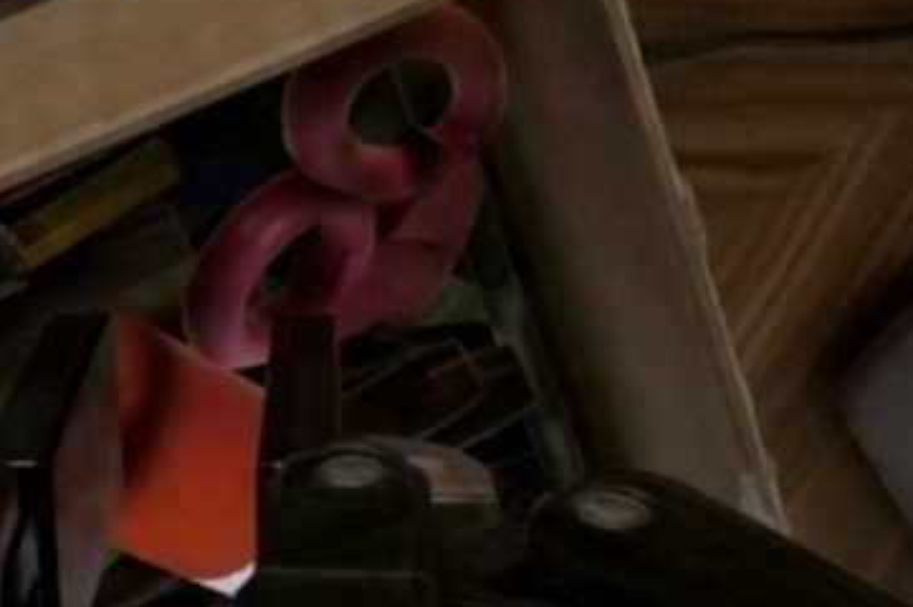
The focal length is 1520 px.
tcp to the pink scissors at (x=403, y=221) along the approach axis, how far Approximately 3.2 centimeters
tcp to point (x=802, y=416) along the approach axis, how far Approximately 15.4 centimeters
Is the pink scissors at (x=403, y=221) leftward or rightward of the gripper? Right
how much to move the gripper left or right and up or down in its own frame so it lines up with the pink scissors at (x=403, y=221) Right by 2.3 centimeters, then up by 1.1 centimeters
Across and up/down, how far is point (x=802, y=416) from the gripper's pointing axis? Right by 11.6 centimeters, then down by 6.8 centimeters
